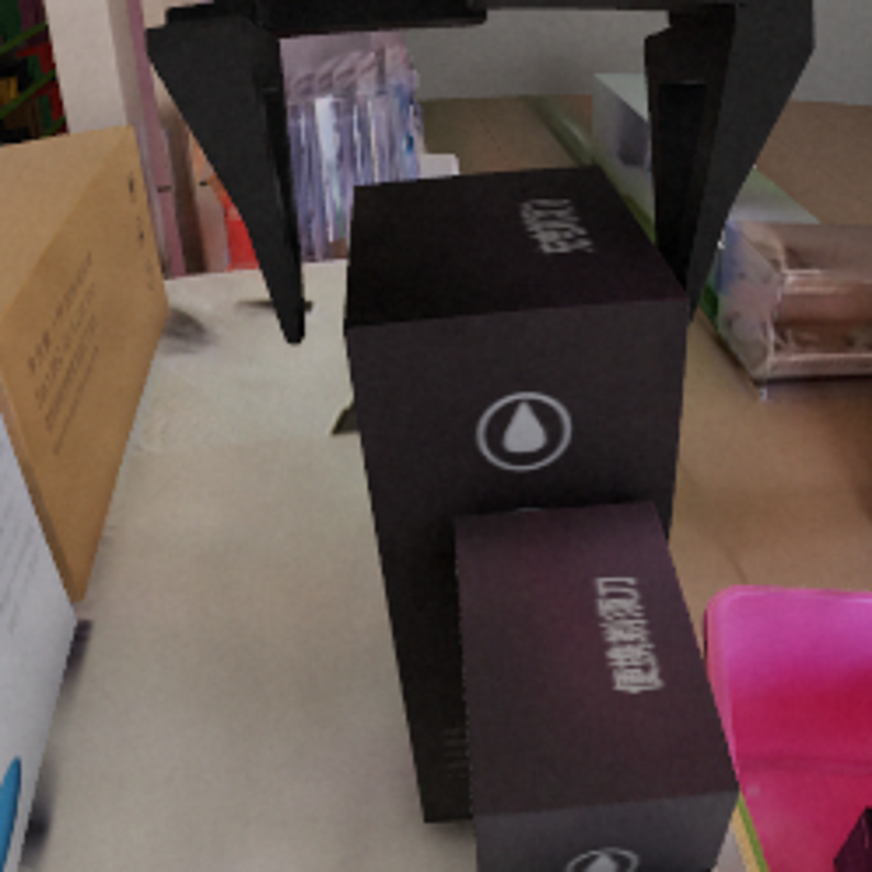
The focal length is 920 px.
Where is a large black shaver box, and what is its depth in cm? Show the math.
Location: (464, 407)
Endpoints: (371, 507), (675, 473)
Size in pixels = √((675 - 371)² + (507 - 473)²) = 306 px
Actual size ≈ 6.5 cm
Depth = focal length × actual size / size in pixels = 920 × 6.5 / 306 = 19.5 cm
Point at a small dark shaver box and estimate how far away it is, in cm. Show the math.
Location: (562, 677)
Endpoints: (469, 783), (731, 762)
Size in pixels = √((731 - 469)² + (783 - 762)²) = 263 px
Actual size ≈ 4.2 cm
Depth = focal length × actual size / size in pixels = 920 × 4.2 / 263 = 14.7 cm
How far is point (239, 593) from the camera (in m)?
0.35
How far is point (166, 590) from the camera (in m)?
0.36
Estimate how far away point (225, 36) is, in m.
0.15
